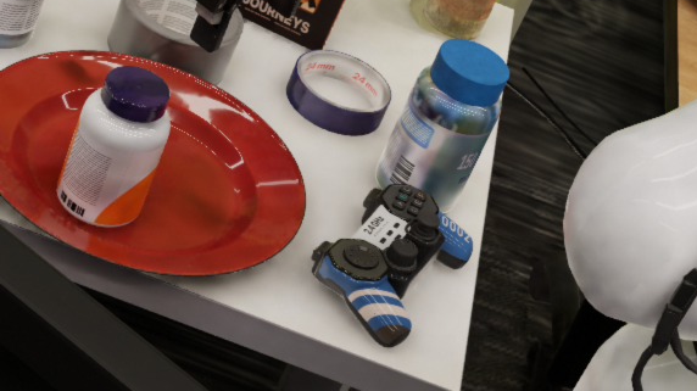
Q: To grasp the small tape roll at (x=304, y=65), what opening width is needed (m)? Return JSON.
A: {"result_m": 0.09}
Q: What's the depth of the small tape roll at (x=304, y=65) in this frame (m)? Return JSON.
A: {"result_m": 1.56}
